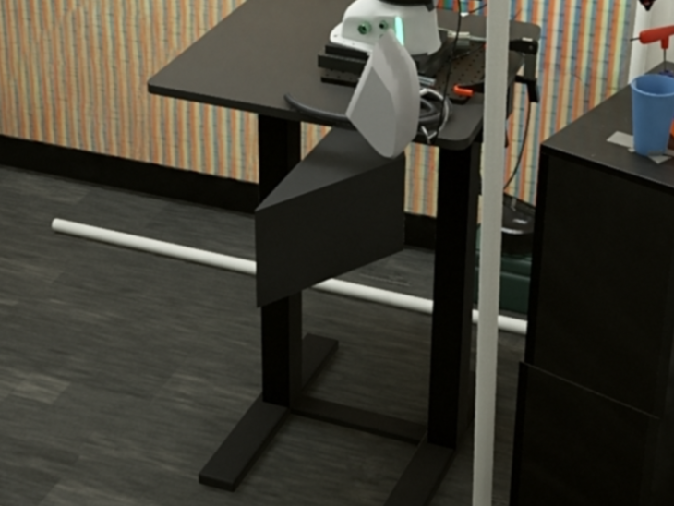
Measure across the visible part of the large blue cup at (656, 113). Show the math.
Physical span ≈ 15.0 cm
Edges: (640, 154), (672, 78)
Apparent span = √((672 - 640)² + (154 - 78)²) = 82 px
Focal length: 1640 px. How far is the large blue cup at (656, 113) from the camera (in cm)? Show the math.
Distance = focal length · physical span / apparent span = 1640 · 15.0 / 82 = 300.0 cm
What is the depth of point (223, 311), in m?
4.314
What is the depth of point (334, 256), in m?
2.995
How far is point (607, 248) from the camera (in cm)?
305.9
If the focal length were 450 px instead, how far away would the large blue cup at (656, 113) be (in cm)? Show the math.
Distance = focal length · physical span / apparent span = 450 · 15.0 / 82 = 82.3 cm
